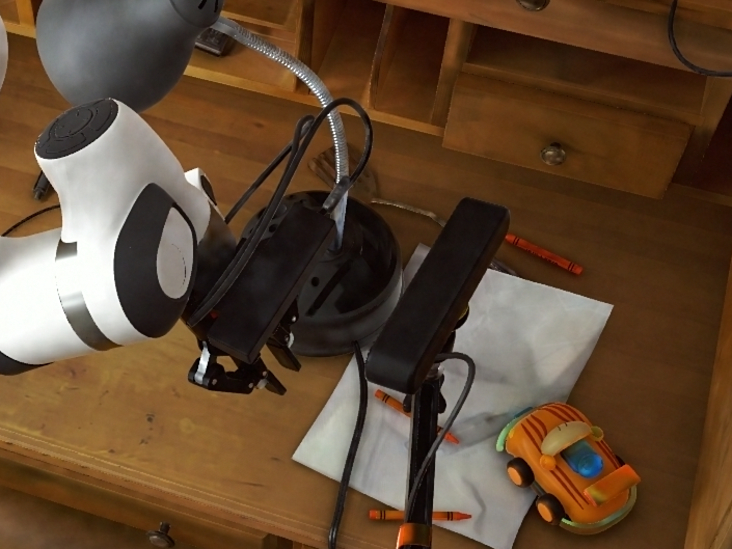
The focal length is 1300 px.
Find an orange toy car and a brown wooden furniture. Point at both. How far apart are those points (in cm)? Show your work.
Orange toy car: pixel (564, 443), depth ≈ 114.3 cm
Brown wooden furniture: pixel (641, 142), depth ≈ 112.3 cm
Difference across the image ≈ 26.9 cm
Depth difference = 114.3 - 112.3 = 2.0 cm
Distance = √(difference across the image² + depth difference²) = √(26.9² + 2.0²) = 27.0 cm
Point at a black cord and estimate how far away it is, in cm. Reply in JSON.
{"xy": [360, 368], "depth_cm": 123.8}
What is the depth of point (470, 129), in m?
1.179
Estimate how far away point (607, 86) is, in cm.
112.3
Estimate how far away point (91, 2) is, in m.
1.005
